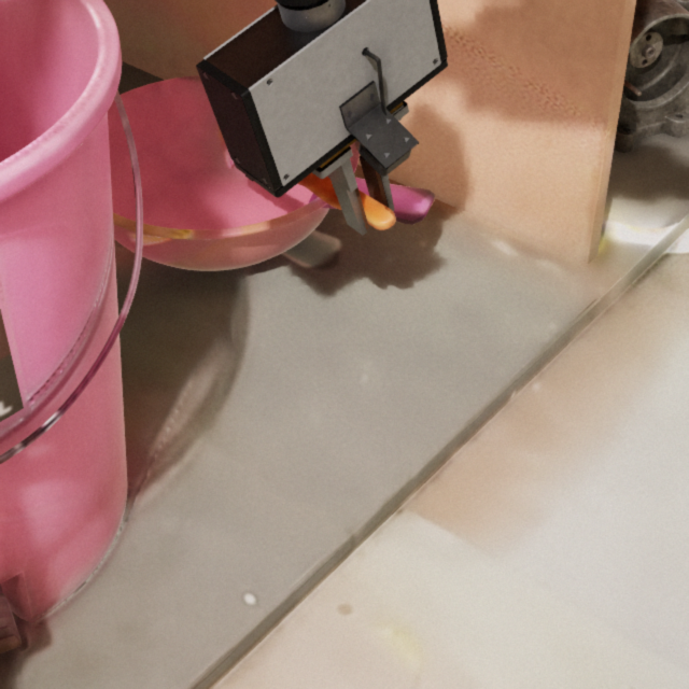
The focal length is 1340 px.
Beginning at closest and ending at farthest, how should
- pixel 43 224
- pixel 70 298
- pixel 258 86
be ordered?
pixel 43 224
pixel 70 298
pixel 258 86

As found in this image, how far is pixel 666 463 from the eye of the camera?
2.977ft

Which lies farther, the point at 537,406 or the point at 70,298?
the point at 537,406

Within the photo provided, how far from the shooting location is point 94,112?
2.031ft

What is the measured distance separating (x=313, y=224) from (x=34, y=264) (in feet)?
1.356

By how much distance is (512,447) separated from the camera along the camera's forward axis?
919 millimetres

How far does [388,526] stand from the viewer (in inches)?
34.05

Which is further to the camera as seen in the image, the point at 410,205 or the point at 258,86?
the point at 410,205

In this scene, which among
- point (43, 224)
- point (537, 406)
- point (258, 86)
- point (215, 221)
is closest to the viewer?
point (43, 224)

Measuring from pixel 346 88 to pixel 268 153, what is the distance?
6.1 centimetres

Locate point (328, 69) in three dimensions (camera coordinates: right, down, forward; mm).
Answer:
(-9, -156, 761)

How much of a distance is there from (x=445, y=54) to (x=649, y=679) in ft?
1.288

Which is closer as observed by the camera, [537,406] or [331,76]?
[331,76]

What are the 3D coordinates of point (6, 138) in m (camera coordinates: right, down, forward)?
(-0.206, -0.126, 0.817)

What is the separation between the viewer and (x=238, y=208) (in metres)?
1.099

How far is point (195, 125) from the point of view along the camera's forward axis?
3.728ft

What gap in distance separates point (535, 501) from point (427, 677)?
15.8 centimetres

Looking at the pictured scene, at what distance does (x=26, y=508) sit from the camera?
0.720 meters

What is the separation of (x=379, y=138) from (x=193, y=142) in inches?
14.88

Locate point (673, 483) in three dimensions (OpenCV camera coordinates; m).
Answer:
(0.219, 0.093, 0.893)

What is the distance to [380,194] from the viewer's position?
87.9 cm

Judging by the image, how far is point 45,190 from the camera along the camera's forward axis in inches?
24.20

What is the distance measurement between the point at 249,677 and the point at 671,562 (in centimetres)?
27.5
